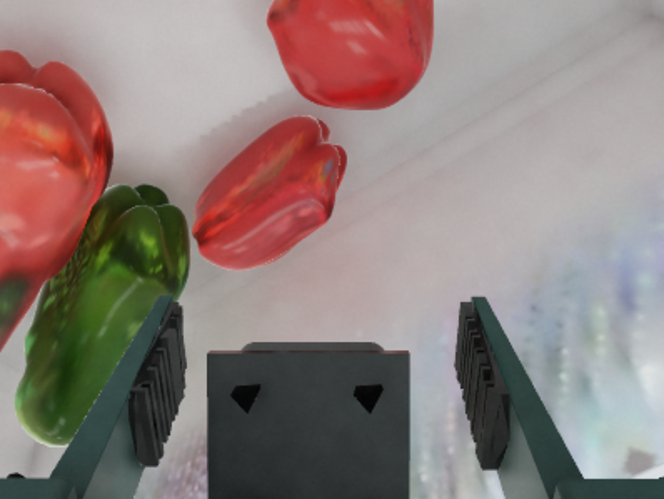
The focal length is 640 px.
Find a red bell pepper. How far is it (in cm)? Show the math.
Location: (336, 35)
Edge pixels: (272, 1), (433, 1)
Span in the image = 433 − 272 = 161 px
Actual span ≈ 7.2 cm
Depth = focal length × actual span ÷ span in the image = 640 × 7.2 ÷ 161 = 28.6 cm
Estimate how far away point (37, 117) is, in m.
0.263
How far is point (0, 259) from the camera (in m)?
0.301
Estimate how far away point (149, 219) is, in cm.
34.2
